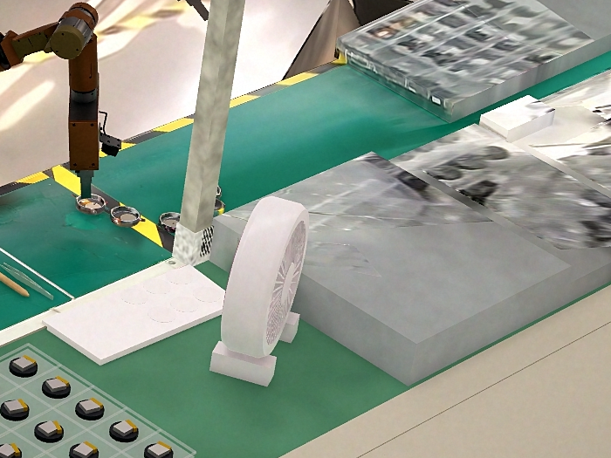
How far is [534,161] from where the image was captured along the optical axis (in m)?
4.359

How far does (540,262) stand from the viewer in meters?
4.018

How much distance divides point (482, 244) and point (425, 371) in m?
0.293

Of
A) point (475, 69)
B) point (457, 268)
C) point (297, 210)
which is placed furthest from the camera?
point (475, 69)

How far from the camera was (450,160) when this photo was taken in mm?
4319

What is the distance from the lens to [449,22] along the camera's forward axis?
15.605 feet

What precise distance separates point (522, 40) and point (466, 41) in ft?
0.356

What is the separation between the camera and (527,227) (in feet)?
13.685

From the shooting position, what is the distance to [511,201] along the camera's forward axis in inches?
166.65

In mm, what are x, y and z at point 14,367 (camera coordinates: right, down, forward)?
(-406, 194, 3691)

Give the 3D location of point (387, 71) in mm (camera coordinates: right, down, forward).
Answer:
(143, -272, 4575)

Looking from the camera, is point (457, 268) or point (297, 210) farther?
point (457, 268)

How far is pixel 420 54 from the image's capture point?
182.26 inches

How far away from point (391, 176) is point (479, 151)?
0.800ft

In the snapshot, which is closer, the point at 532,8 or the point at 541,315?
the point at 541,315

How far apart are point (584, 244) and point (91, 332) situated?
2.745 feet

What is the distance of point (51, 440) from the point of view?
356.3 cm
